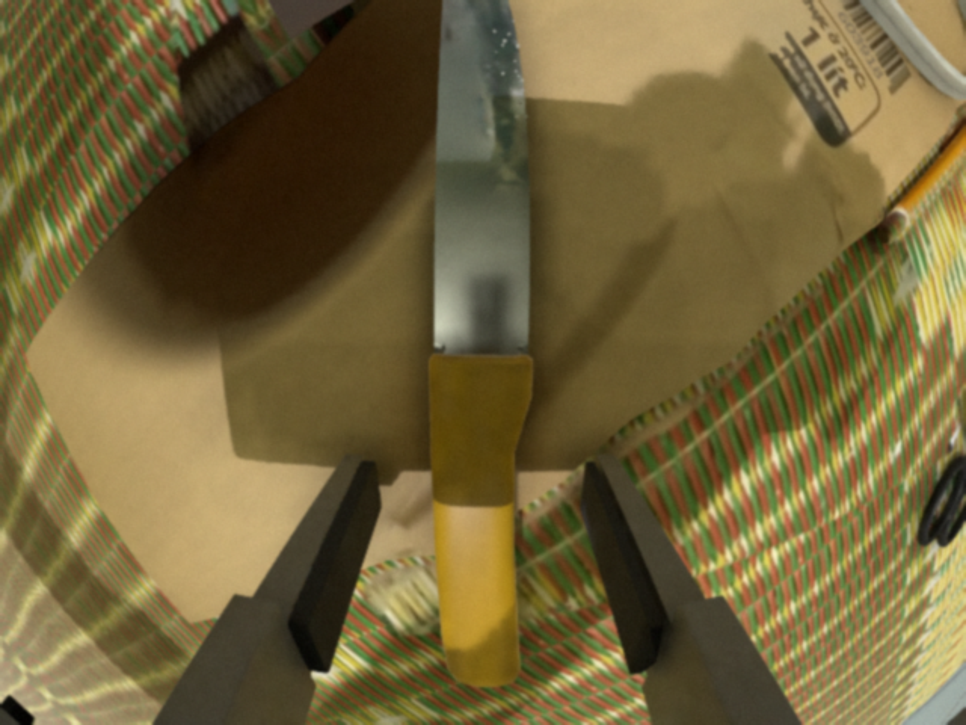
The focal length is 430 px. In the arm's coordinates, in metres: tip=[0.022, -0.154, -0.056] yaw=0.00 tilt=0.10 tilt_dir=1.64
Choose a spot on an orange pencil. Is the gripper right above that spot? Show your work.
Orange pencil: pixel (907, 215)
Where the gripper would land: (480, 472)
Error right in the picture: about 0.132 m
Error up in the picture: about 0.072 m
Picture right, in the arm's axes = (cos(yaw), sin(yaw)) = (cos(0.00), sin(0.00)) = (1.000, 0.000)
Picture up, in the arm's axes = (-sin(yaw), cos(yaw)) = (0.000, 1.000)
Move = error right * picture right + error up * picture up = 0.132 * (1.000, 0.000) + 0.072 * (0.000, 1.000) = (0.132, 0.072) m
Target = tip + move = (0.022, -0.154) + (0.132, 0.072) = (0.154, -0.082) m
Length of the move = sqrt(0.132^2 + 0.072^2) = 0.150 m
Lined up (within 0.02 m)? 0.150 >= 0.02, so no
